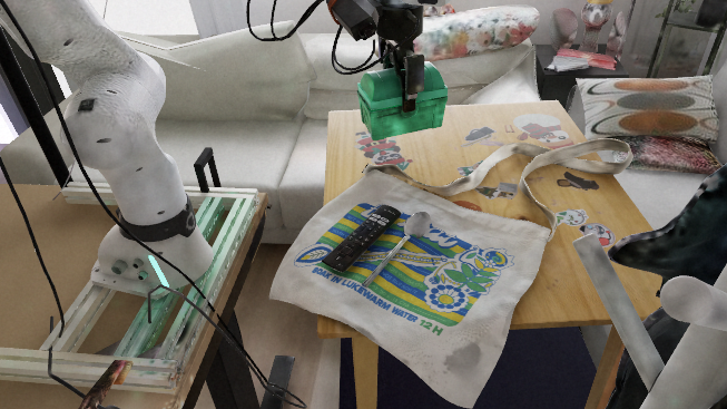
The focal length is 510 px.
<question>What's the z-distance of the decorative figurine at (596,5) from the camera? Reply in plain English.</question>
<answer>About 7 ft from the camera.</answer>
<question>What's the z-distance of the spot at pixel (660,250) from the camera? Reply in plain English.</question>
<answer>About 1 ft from the camera.</answer>
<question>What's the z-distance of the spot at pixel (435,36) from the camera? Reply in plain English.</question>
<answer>About 7 ft from the camera.</answer>
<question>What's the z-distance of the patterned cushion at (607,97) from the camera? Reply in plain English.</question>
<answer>About 6 ft from the camera.</answer>
